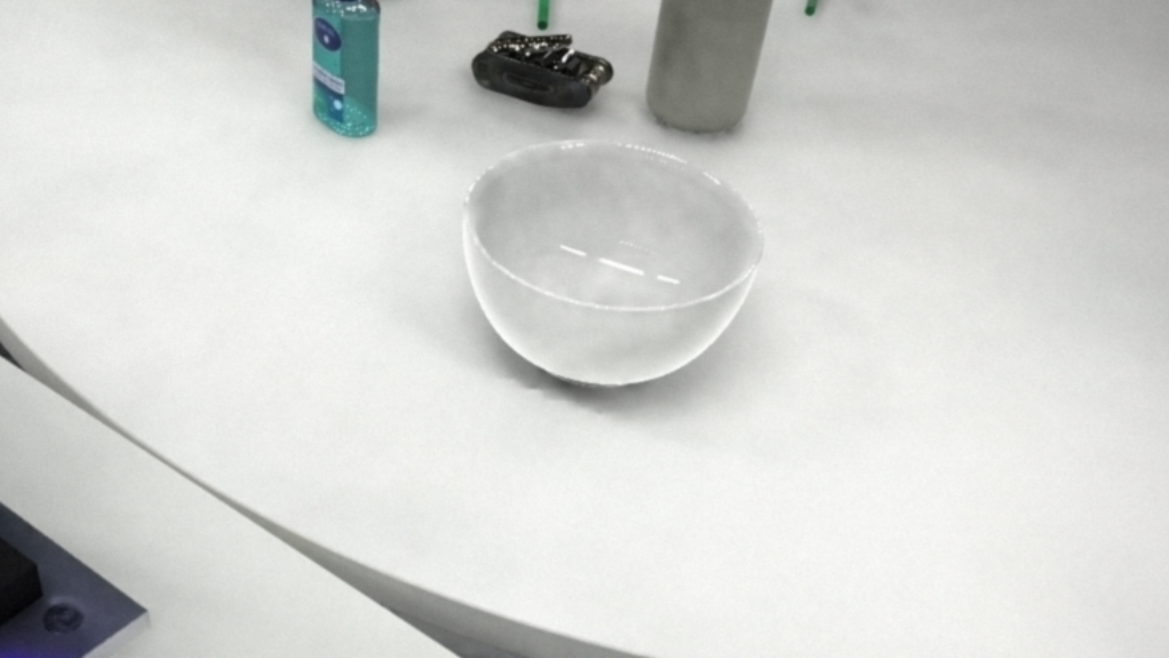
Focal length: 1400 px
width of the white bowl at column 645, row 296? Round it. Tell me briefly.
It's about 14 cm across.
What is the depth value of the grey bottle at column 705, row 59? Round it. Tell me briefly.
Around 89 cm.
